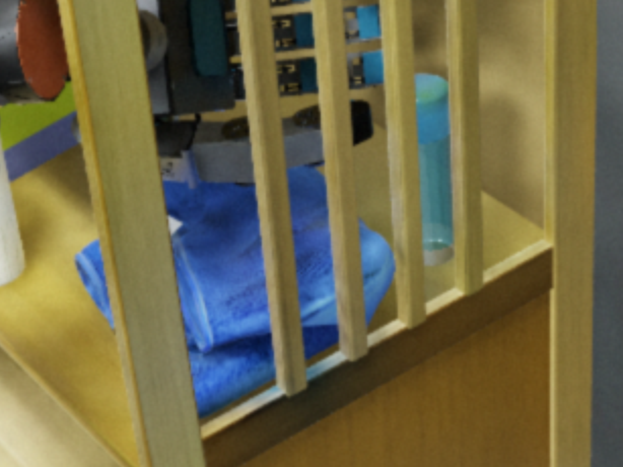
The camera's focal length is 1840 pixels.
1. Which one's nearer, the surface at <53, 17> or the surface at <43, 437>?
the surface at <53, 17>
2. Tell me the distance from the camera to the surface at <191, 277>.
The surface at <191, 277> sits about 3.9 feet away.
3. Estimate the distance that separates the surface at <43, 437> and the surface at <477, 313>.
1.1 feet
4. Distance of the surface at <343, 447> relative to the surface at <191, 277>?
Around 0.5 feet.
5. Estimate the distance between the camera and the surface at <445, 459>.
It's about 4.3 feet away.
6. i need the depth for the surface at <358, 118>
3.9 feet.
